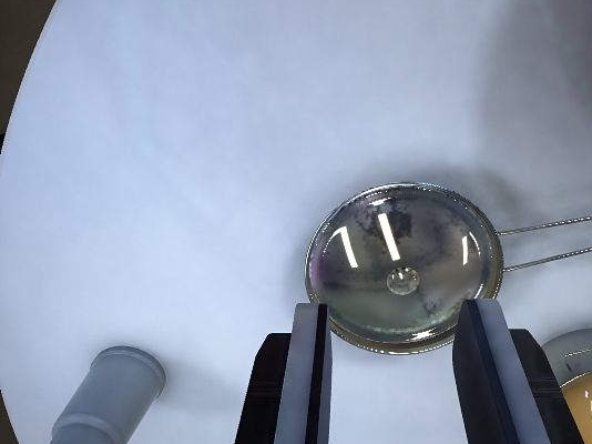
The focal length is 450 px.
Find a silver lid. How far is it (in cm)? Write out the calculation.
Location: (391, 242)
Opposite edges: (309, 264), (493, 264)
Size in the image = 493 - 309 = 184 px
Actual size ≈ 9.1 cm
Depth = focal length × actual size / size in the image = 450 × 9.1 / 184 = 22.3 cm
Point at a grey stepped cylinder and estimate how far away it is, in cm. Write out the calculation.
Location: (82, 427)
Opposite edges: (71, 398), (130, 438)
Size in the image = √((130 - 71)² + (438 - 398)²) = 71 px
Actual size ≈ 4.0 cm
Depth = focal length × actual size / size in the image = 450 × 4.0 / 71 = 25.4 cm
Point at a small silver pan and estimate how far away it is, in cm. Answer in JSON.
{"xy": [499, 265], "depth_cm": 22.2}
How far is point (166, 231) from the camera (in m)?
0.244
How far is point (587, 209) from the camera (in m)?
0.238
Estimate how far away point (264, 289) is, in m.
0.260
